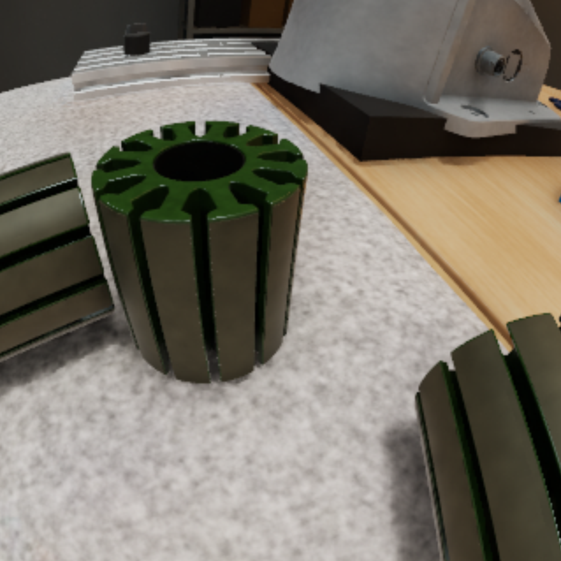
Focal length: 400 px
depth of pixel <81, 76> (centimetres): 20.5
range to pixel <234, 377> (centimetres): 8.3
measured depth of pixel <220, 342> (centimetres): 7.3
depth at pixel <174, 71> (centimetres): 23.1
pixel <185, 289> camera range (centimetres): 6.2
